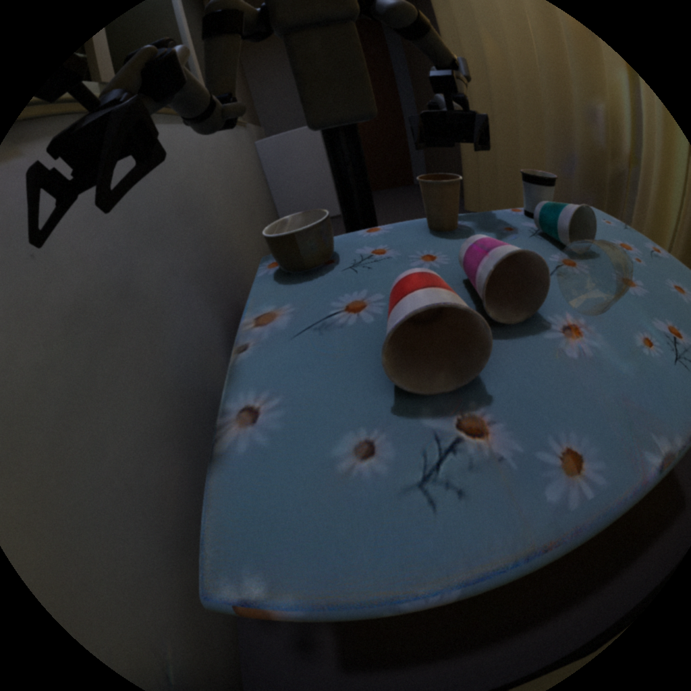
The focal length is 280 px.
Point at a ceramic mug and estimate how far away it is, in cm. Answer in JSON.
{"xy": [310, 237], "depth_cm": 35.1}
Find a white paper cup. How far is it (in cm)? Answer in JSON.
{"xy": [509, 287], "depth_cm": 25.8}
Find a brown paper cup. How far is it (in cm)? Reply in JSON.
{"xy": [447, 208], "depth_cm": 37.5}
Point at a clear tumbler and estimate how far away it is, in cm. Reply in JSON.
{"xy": [592, 282], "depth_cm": 23.7}
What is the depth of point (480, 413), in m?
0.178
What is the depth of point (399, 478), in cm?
15.9
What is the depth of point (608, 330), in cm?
19.0
